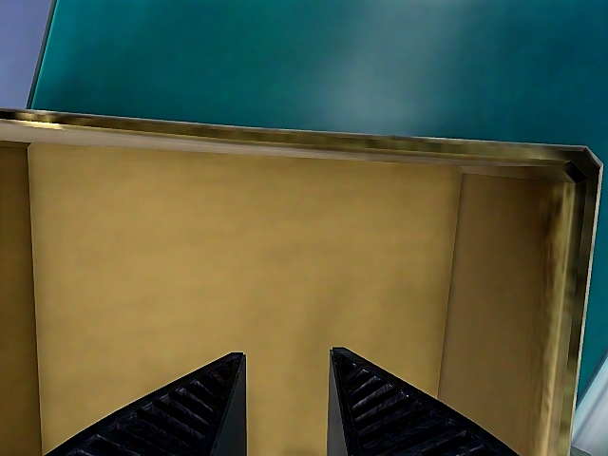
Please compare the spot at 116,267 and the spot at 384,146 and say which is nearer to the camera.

Looking at the spot at 116,267 and the spot at 384,146, what sits nearer the lens is the spot at 384,146.

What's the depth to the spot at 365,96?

Along the camera's viewing axis, the spot at 365,96 is 9.6 in out.

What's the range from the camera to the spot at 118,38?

The picture puts the spot at 118,38 at a depth of 10.5 in.

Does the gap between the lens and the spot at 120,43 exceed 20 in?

no

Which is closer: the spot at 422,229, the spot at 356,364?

Of the two, the spot at 422,229 and the spot at 356,364, the one nearest the camera is the spot at 356,364.

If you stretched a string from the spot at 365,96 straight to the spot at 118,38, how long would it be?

The straight-line distance between the spot at 365,96 and the spot at 118,38 is 5.8 in.

